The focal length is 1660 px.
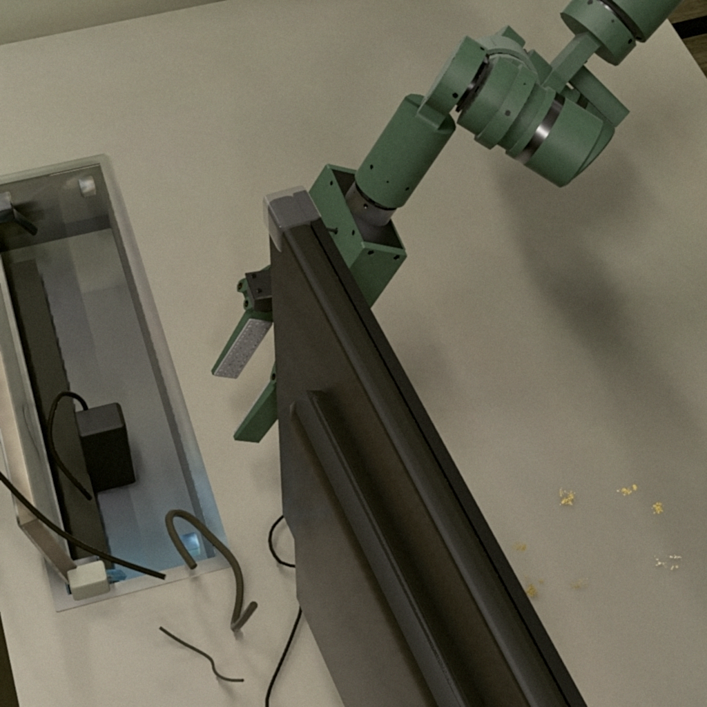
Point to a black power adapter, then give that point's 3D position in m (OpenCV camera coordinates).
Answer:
(94, 429), at (-0.223, 0.065, 1.427)

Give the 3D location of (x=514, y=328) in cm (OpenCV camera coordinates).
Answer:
(14.5, -2.2, 149.3)

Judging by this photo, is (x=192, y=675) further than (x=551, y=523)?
No

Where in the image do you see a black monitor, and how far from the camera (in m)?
(364, 480), 0.961 m

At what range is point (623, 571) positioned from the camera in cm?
133.2

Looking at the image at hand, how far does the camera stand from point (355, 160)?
163.2 centimetres

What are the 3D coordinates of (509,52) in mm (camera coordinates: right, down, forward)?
(117, -227, 1252)

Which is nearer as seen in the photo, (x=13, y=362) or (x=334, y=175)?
(x=334, y=175)

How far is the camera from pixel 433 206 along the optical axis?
1.592 meters

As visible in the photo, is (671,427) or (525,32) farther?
(525,32)

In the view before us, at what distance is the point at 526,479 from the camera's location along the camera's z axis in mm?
1389

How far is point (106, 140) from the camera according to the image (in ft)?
5.425

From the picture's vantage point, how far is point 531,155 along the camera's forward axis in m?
1.151

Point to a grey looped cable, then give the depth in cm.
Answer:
[190, 562], 127.7 cm

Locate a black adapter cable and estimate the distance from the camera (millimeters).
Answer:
(49,440), 1393 millimeters

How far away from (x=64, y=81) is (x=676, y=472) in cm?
75.4

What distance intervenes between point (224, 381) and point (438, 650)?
23.89 inches

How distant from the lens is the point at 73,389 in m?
1.569

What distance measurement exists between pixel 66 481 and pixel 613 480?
1.563 ft

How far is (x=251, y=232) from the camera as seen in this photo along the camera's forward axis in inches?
61.90

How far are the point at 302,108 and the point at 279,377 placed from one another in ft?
2.020
